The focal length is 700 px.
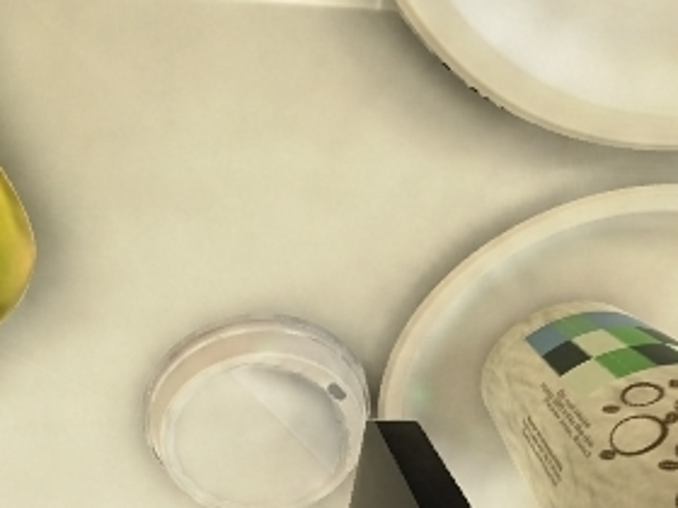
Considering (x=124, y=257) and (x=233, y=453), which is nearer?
(x=124, y=257)

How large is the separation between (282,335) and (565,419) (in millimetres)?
89

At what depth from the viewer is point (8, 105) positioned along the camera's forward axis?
0.206 m

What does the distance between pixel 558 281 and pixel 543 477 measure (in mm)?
75

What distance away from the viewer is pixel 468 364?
28.4cm

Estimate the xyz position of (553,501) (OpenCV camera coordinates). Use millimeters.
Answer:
(58, 73, 224)

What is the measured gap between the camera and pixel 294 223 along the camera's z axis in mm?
246

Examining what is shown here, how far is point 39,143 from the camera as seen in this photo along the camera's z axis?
0.213m

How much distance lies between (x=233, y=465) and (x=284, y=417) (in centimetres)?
2.8

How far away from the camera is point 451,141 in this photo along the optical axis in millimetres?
249

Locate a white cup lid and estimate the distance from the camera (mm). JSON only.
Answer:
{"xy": [308, 402], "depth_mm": 260}

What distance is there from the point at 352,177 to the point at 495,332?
3.26 inches

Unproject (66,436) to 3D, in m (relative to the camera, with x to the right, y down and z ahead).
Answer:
(-0.108, 0.073, 0.257)

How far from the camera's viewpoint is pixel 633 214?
258 millimetres

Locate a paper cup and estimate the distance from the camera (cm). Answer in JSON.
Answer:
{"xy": [625, 475], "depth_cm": 20.3}

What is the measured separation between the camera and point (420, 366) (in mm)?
269

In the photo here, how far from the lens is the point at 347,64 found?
23.0 centimetres
